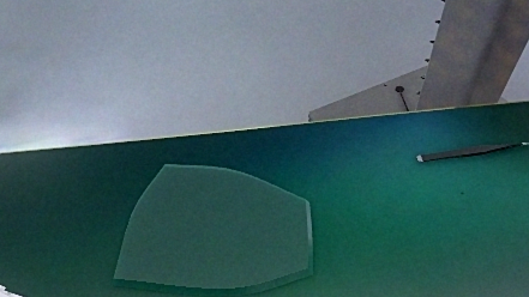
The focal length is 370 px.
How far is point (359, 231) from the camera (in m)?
0.362
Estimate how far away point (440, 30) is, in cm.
80.2
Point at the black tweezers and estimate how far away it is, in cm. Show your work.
Pixel: (461, 152)
Opposite edges: (416, 159), (520, 144)
Size in pixels = √((520 − 416)² + (159 − 144)²) = 105 px
True size ≈ 12.3 cm
Depth = focal length × true size / size in pixels = 370 × 12.3 / 105 = 43.3 cm
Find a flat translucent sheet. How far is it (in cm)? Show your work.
Pixel: (238, 225)
Opposite edges: (128, 223), (311, 240)
Size in pixels = √((311 − 128)² + (240 − 223)²) = 184 px
True size ≈ 17.8 cm
Depth = focal length × true size / size in pixels = 370 × 17.8 / 184 = 35.8 cm
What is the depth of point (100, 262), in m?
0.345
